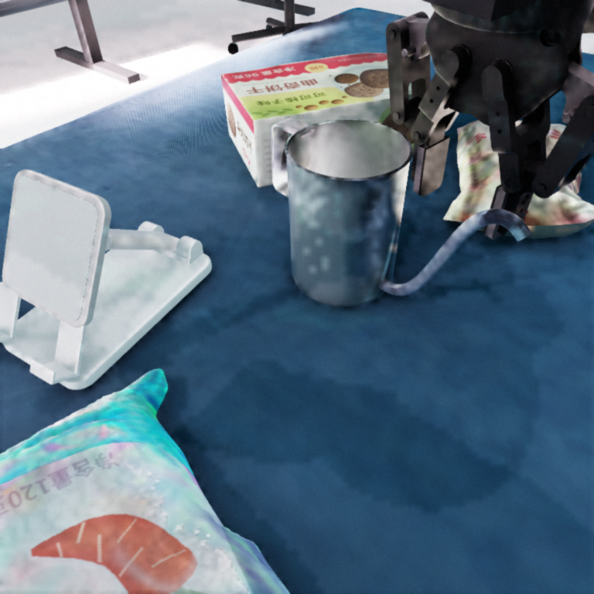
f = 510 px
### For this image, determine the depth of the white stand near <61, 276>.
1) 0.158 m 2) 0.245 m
2

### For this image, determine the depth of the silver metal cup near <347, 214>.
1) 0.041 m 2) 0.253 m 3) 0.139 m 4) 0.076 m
2

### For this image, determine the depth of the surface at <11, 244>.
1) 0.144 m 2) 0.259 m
2

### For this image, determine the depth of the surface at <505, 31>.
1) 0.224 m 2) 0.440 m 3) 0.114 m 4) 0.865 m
1

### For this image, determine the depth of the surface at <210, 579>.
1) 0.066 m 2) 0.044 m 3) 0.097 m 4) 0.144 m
4

